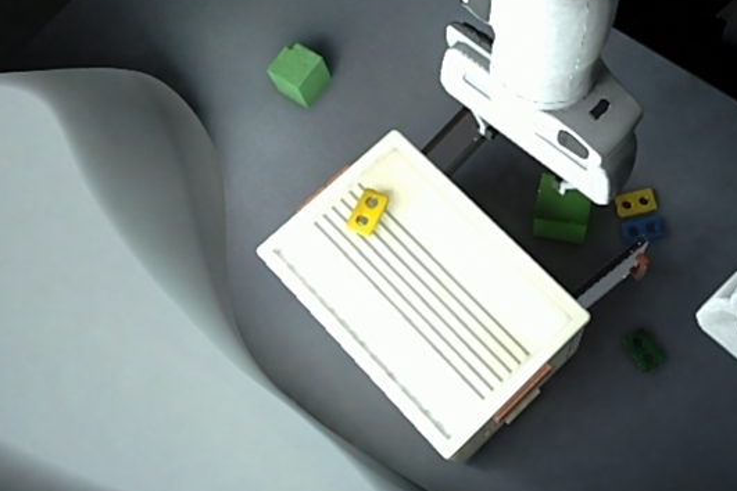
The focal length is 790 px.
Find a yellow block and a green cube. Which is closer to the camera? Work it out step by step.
Yellow block: at (368, 193), depth ≈ 76.4 cm
Green cube: at (311, 74), depth ≈ 95.6 cm
Comparison: 76.4 < 95.6
Answer: yellow block
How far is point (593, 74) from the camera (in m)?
0.62
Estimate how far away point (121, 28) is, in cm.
104.9
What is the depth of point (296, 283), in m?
0.75
